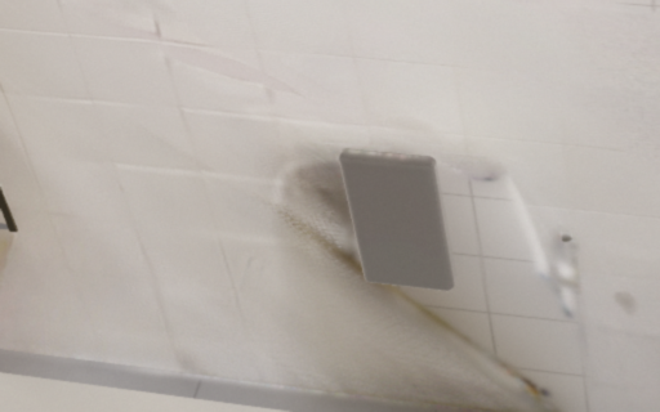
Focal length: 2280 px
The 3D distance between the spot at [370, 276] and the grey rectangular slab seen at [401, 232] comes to 0.5 feet.
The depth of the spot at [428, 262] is 12.9 feet.
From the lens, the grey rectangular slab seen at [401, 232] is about 12.7 feet away.
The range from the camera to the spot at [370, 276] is 13.1 feet.
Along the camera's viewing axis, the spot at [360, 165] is 12.4 feet out.
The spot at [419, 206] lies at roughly 12.5 feet from the camera.
